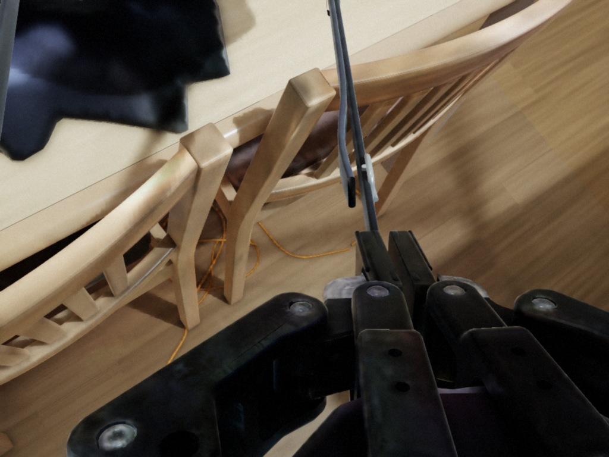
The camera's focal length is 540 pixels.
The power cord located at (206, 290) appears at a camera distance of 128 centimetres.
In camera coordinates, the wooden chair located at (125, 238) has a depth of 41 centimetres.
The spot at pixel (567, 100) is at a depth of 171 centimetres.
The camera's distance to the spot at pixel (152, 304) comes out to 125 centimetres.
